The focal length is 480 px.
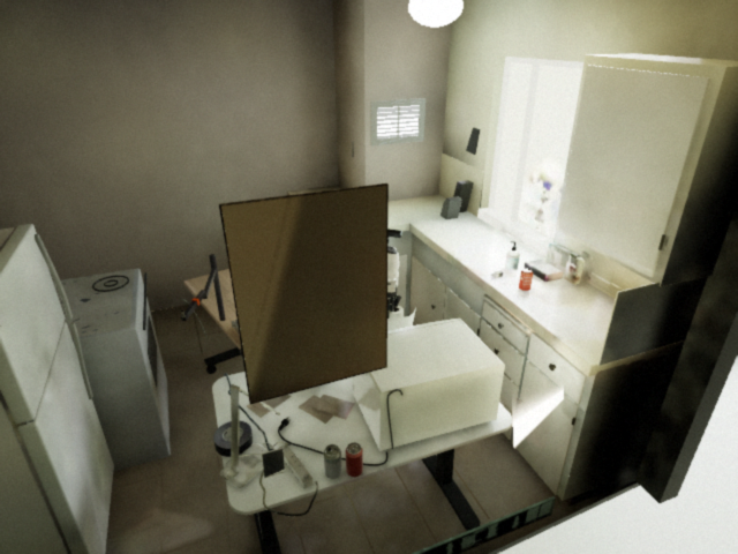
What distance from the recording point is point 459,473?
2742 mm

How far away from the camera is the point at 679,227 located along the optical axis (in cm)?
188.6

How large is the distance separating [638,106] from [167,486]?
9.768ft

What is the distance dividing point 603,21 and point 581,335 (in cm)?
156.7

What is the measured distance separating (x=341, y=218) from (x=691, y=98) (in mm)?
1398

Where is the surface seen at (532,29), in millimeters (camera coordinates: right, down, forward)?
(979, -1483, 2877)

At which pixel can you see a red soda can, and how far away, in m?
(351, 458), 1.767 m

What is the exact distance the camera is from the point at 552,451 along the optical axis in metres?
2.491

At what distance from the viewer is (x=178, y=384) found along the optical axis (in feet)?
11.280

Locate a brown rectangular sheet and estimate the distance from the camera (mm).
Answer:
(328, 405), 2157 mm

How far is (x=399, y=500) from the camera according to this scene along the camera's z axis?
2588 mm

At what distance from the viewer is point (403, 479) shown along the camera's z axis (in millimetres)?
2708

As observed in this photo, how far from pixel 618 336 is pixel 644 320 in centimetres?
13.9

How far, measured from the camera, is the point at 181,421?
10.213ft

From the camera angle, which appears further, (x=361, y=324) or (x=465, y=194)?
(x=465, y=194)

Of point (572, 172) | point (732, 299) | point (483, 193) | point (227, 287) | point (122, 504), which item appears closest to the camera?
point (732, 299)

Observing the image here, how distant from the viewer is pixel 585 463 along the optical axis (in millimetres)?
2420

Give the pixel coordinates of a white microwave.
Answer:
(468, 371)

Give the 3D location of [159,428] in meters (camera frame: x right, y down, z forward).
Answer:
(-1.201, 0.870, 2.752)

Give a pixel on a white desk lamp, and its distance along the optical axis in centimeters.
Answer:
(242, 476), 180.8 centimeters

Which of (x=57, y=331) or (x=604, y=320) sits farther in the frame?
(x=604, y=320)
